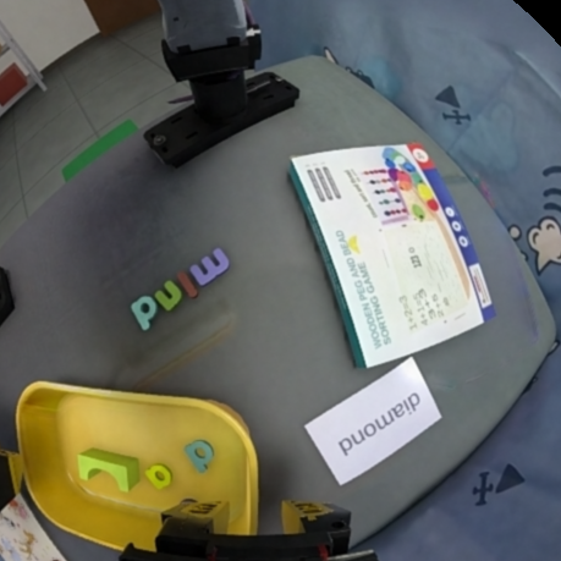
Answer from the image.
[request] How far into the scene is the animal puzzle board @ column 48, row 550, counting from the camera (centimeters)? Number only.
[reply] 14.7
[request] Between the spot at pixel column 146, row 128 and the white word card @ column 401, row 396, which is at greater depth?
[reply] spot at pixel column 146, row 128
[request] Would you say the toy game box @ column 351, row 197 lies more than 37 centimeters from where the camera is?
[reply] Nope.
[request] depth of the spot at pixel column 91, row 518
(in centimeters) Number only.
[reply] 15.6
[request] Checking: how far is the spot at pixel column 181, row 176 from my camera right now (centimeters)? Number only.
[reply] 29.6
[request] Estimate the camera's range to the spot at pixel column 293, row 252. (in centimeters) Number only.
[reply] 27.4
